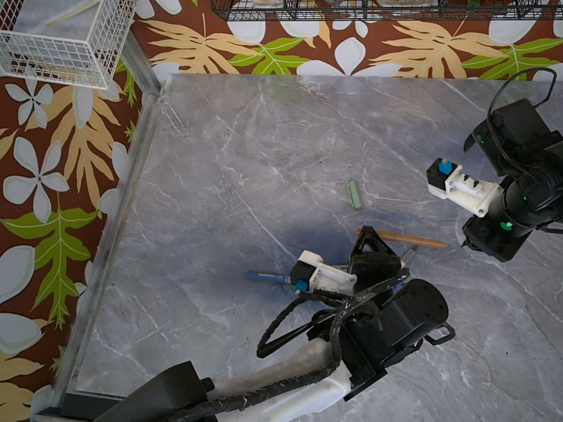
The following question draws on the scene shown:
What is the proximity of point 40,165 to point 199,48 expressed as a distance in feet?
1.359

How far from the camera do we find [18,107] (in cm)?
66.4

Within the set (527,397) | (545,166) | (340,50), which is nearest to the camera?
(545,166)

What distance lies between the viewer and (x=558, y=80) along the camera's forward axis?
0.868 metres

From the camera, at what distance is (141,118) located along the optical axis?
1.023 meters

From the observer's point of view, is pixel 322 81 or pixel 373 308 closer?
pixel 373 308

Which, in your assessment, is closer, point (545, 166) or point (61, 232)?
point (545, 166)

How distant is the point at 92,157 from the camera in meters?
0.856

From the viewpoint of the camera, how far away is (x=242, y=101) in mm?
946

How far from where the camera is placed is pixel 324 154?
0.861 m

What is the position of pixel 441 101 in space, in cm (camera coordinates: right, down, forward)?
(33.4, -23.0, 87.4)

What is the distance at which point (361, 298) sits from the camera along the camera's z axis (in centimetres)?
42.5

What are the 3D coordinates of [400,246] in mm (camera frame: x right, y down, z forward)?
(216, 64, 760)

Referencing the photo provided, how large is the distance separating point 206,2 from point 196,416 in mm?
758

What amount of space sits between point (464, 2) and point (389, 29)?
0.452 feet

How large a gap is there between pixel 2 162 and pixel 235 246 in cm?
38.8

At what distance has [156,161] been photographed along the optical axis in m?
0.911
